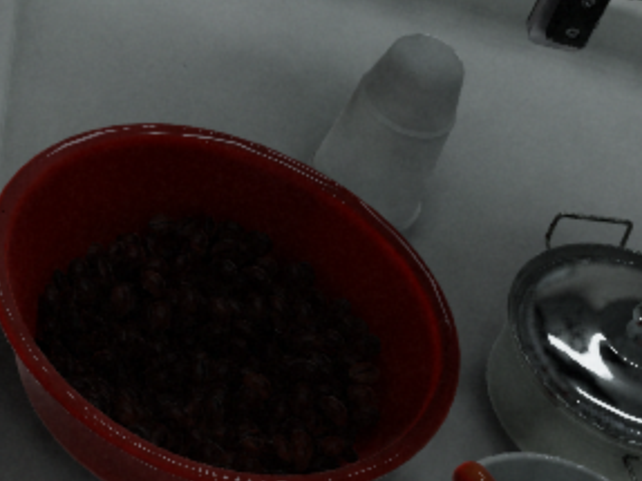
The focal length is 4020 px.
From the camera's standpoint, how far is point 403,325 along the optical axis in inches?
53.75

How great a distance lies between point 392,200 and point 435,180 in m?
0.05

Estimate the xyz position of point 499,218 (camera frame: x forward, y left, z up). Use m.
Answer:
(1.497, -0.067, 0.008)

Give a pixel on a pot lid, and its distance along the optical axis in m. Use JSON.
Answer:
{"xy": [605, 359], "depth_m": 1.394}

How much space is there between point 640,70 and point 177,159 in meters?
0.27

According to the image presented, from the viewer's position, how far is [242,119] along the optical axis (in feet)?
4.87

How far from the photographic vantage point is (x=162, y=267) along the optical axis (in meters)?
1.37

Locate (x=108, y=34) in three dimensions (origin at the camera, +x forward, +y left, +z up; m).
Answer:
(1.490, 0.079, 0.076)

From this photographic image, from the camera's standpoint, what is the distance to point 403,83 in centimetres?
142.4

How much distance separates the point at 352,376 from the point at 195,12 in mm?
218

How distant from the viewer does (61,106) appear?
1.45 m

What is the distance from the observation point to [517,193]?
59.48 inches

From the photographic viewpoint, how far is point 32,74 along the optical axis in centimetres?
145.9

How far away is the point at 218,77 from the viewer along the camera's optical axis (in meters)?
1.50

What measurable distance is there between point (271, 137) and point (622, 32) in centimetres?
17.2
